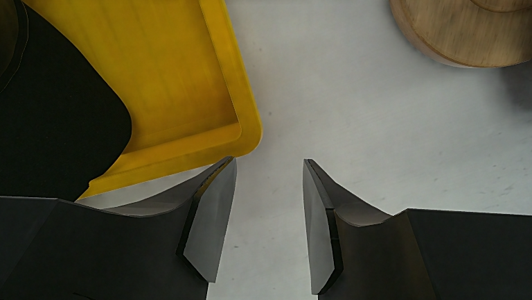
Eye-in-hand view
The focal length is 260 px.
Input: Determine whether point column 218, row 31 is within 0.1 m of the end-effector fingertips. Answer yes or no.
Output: Yes.
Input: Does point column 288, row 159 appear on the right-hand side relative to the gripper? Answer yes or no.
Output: Yes.
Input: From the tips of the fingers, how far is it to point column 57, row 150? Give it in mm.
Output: 151 mm.
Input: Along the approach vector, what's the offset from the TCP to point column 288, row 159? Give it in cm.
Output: 5.6 cm.
